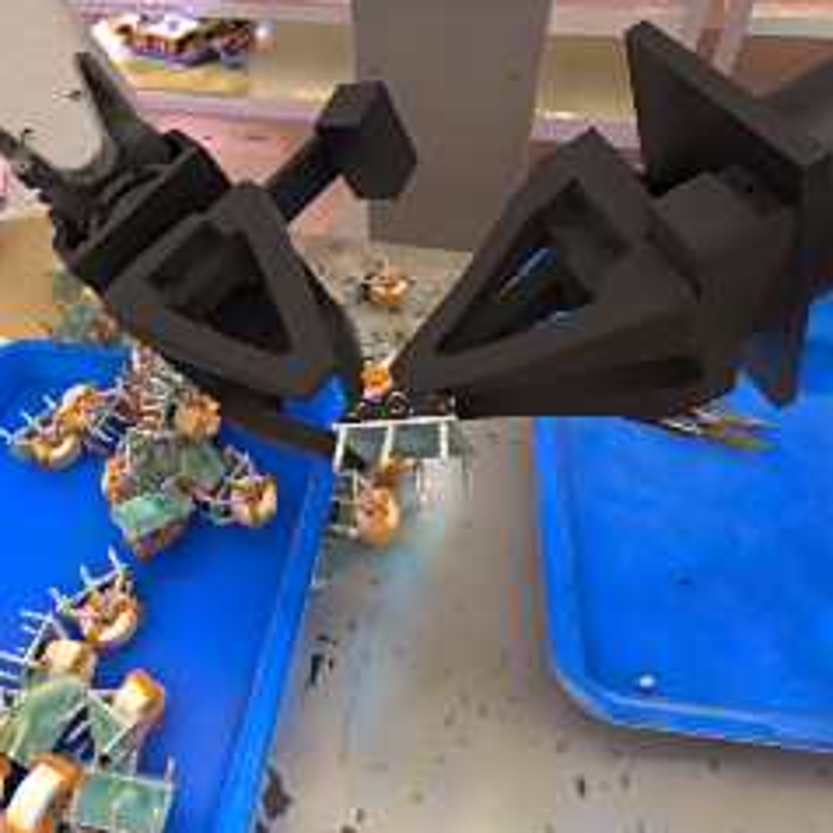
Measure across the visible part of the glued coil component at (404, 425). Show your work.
True size: about 3.7 cm
Edge pixels: (332, 425), (462, 425)
Size in pixels = 462 - 332 = 130 px
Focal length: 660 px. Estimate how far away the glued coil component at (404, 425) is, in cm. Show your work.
Depth = focal length * true size / size in pixels = 660 * 3.7 / 130 = 18.8 cm
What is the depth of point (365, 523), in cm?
34.3
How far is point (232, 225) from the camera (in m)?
0.220
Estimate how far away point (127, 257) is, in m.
0.243
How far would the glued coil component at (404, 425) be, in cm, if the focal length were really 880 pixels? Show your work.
Depth = focal length * true size / size in pixels = 880 * 3.7 / 130 = 25.0 cm
